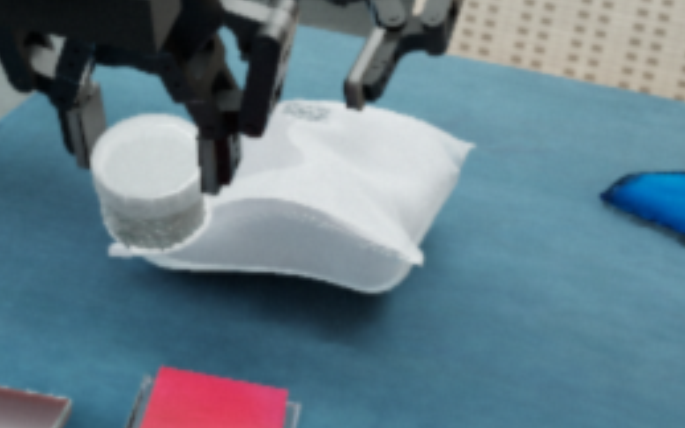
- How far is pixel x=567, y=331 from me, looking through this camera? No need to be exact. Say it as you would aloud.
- Thirty-eight inches.
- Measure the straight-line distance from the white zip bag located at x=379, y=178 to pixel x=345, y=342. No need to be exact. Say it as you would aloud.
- Five inches.
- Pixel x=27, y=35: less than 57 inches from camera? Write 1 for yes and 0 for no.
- 1
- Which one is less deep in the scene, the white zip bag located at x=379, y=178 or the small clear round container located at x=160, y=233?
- The small clear round container.
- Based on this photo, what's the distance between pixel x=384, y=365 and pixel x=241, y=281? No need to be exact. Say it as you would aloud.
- Five inches.
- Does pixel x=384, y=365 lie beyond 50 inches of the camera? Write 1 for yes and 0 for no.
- 0
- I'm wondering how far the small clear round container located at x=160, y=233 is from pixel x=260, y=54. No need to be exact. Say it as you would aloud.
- Five inches.
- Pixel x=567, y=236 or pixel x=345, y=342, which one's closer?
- Pixel x=345, y=342.
